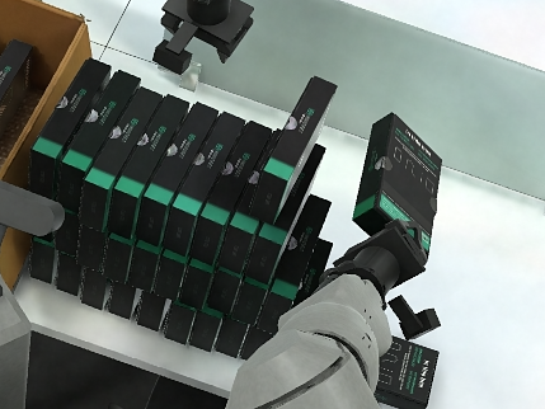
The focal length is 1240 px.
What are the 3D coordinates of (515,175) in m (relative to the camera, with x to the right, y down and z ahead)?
(0.441, -0.052, 2.257)

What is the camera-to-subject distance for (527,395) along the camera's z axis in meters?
2.06

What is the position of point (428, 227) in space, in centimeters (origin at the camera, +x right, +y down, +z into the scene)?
(20.3, 3.1, 161.0)

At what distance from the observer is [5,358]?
4.099ft

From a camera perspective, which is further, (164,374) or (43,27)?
(43,27)

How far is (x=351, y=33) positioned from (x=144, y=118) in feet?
1.50

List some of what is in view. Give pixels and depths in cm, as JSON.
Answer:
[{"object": "stacked box", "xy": [314, 107], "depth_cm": 175.7}]

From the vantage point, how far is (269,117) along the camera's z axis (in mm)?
2301

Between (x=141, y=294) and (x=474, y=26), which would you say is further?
(x=474, y=26)

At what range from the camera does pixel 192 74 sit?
2.27 m

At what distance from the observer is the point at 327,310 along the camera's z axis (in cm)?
116.3

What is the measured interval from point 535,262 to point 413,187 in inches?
26.47

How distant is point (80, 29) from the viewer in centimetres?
205.5

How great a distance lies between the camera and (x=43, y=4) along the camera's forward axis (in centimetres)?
207.0

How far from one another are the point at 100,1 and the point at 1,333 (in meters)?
1.28

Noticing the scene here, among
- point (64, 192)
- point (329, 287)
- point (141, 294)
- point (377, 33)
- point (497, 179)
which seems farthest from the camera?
point (497, 179)

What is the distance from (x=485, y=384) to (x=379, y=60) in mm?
577

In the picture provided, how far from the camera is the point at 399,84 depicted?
2164 millimetres
